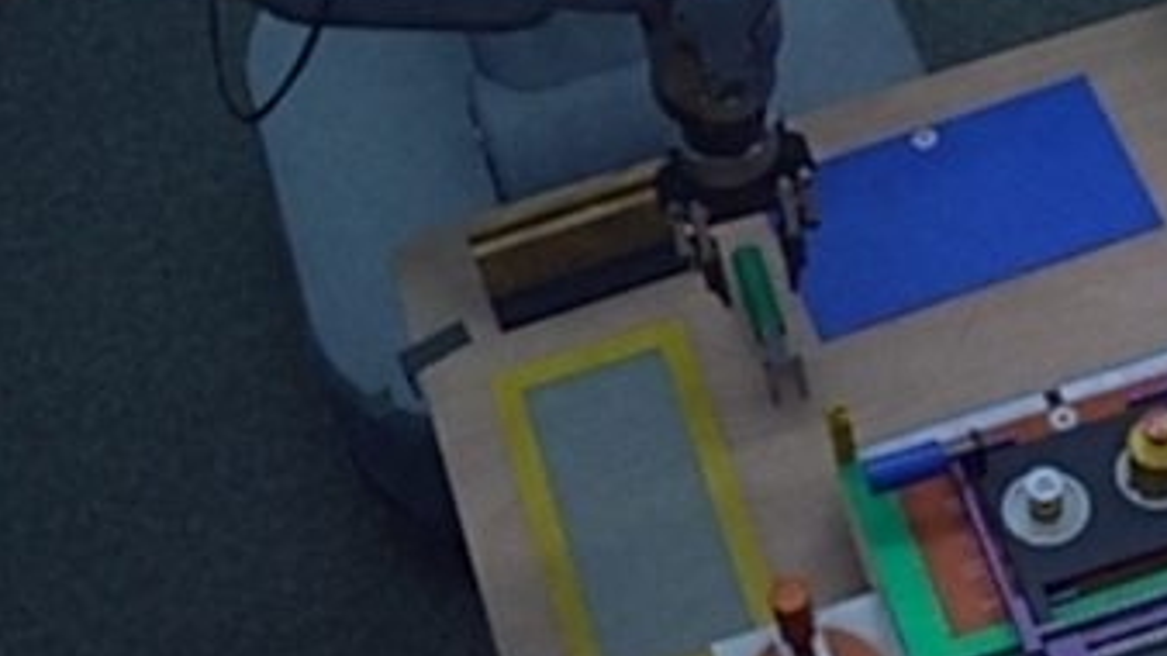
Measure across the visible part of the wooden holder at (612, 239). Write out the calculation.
True size ≈ 7.1 cm
Edges: (560, 197), (596, 303)
Size in the image = √((596 - 560)² + (303 - 197)²) = 112 px
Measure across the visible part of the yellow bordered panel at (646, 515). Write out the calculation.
True size ≈ 12.6 cm
Edges: (539, 548), (738, 487)
Size in the image = √((738 - 539)² + (548 - 487)²) = 208 px
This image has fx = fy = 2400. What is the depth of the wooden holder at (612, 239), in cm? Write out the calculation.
Depth = focal length × true size / size in the image = 2400 × 7.1 / 112 = 152.1 cm
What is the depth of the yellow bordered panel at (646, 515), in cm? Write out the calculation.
Depth = focal length × true size / size in the image = 2400 × 12.6 / 208 = 145.4 cm
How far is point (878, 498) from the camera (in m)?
1.375
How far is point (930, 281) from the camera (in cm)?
152.8
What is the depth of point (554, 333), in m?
1.538
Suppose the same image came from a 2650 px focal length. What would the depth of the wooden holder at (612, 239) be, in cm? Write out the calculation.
Depth = focal length × true size / size in the image = 2650 × 7.1 / 112 = 168.0 cm
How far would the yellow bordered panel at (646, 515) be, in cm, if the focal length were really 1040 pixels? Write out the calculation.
Depth = focal length × true size / size in the image = 1040 × 12.6 / 208 = 63.0 cm
